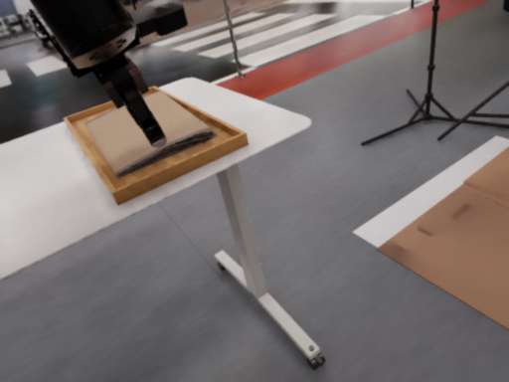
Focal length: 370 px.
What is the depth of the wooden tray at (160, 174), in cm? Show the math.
Physical span ~ 25.2 cm
Opposite edges: (113, 196), (243, 137)
Apparent span = sqrt((243 - 113)**2 + (196 - 137)**2) = 143 px
Depth = focal length * physical span / apparent span = 370 * 25.2 / 143 = 65.2 cm
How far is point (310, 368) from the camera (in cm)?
112.4
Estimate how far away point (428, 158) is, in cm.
193.1
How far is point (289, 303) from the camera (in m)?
1.34
